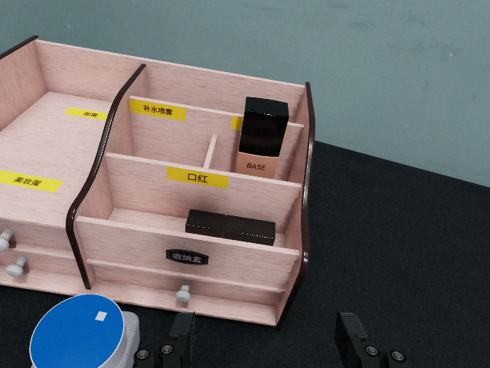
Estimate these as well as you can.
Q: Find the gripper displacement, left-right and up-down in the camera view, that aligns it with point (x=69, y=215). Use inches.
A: Move the gripper 5.2 inches left and 1.2 inches up.
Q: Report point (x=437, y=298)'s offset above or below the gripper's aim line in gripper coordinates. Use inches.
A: The up/down offset of point (x=437, y=298) from the tool axis, in the end effector's frame, is 3.5 inches down.
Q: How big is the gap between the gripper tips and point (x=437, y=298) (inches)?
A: 9.8 inches in a straight line.
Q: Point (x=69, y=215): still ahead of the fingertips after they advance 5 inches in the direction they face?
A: No
